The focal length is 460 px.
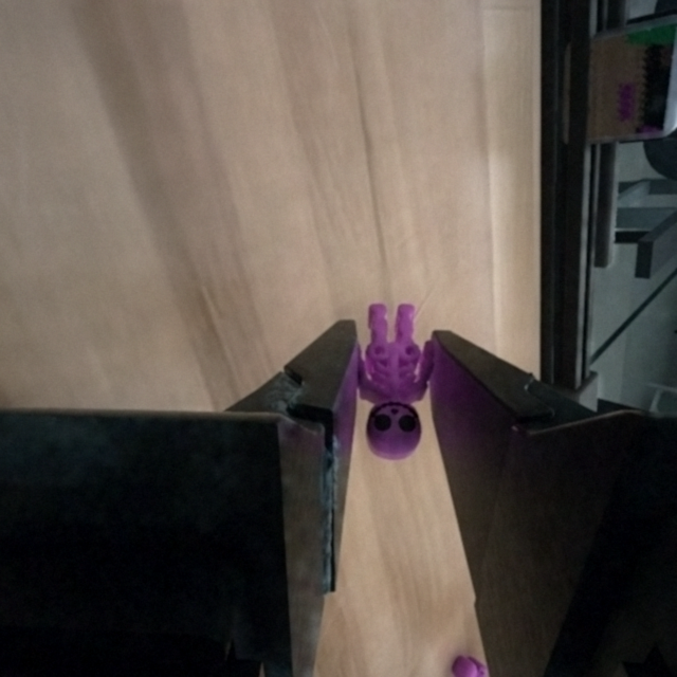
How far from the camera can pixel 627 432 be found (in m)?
0.038

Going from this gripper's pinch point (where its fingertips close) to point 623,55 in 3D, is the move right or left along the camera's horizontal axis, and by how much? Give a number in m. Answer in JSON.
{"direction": "right", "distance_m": 0.099}

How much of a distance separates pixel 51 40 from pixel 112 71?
1.1 centimetres

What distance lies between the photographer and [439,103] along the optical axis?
160 mm

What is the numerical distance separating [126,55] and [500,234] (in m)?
0.160

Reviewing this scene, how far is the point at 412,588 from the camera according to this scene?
0.697 feet

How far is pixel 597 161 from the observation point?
0.210 m

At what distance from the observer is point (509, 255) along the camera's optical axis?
0.700 feet

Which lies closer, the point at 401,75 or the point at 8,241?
the point at 8,241

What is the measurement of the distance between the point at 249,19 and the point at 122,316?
7.6cm

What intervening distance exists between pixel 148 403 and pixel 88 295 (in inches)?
1.14

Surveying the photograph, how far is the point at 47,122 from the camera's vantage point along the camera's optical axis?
3.42 inches

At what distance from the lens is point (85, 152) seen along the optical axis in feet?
0.302

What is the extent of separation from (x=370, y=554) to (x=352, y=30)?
18.2cm

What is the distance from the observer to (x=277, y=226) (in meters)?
0.126

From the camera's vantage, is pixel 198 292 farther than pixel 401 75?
No

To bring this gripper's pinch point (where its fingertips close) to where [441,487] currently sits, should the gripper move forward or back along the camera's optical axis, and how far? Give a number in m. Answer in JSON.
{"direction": "forward", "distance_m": 0.102}

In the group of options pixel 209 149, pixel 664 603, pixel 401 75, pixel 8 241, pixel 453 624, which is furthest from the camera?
pixel 453 624

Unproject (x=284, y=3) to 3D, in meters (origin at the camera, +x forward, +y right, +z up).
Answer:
(0.114, -0.013, 0.083)

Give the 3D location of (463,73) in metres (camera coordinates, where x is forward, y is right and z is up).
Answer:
(0.166, 0.045, 0.095)

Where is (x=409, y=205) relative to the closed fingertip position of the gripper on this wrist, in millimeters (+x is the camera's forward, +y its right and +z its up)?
(50, 13, 47)

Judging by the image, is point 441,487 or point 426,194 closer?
point 426,194

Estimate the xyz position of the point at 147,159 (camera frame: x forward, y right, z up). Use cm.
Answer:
(10.0, -4.1, 3.9)

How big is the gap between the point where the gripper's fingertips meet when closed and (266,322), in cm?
3.8

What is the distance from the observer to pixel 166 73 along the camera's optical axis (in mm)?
99

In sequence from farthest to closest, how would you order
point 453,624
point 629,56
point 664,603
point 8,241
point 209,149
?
point 453,624 > point 629,56 > point 209,149 > point 8,241 > point 664,603

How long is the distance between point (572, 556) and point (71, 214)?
101 millimetres
